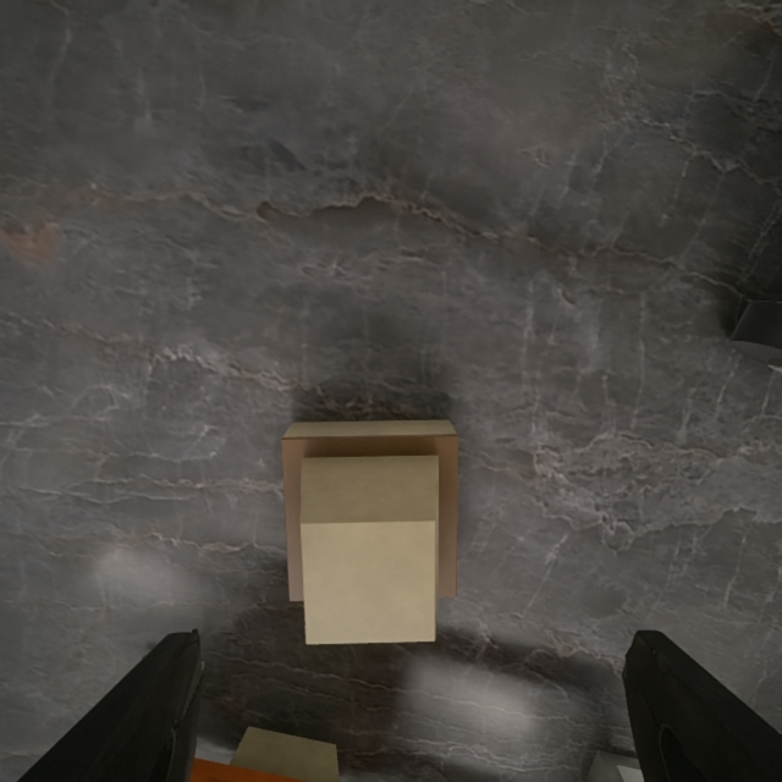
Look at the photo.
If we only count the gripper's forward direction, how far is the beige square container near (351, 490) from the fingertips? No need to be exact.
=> About 4 cm, forward only.
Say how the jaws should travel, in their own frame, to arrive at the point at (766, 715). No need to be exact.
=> Move 13 cm right, 10 cm down and 5 cm forward.
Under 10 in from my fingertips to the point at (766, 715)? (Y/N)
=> Y
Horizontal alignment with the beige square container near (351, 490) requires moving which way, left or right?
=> Should be left.
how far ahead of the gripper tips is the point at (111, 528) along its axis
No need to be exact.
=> Around 7 cm forward.
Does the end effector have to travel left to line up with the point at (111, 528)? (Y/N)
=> Y
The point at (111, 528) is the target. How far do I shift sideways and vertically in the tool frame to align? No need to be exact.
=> Aligning the claw with the point at (111, 528) in the gripper frame takes 10 cm left and 3 cm down.
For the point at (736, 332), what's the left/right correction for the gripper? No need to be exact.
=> I'd say 9 cm right.
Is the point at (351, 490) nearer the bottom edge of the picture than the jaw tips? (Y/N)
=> N.
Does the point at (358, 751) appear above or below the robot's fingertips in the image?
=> In the image, the point at (358, 751) is below the robot's fingertips.
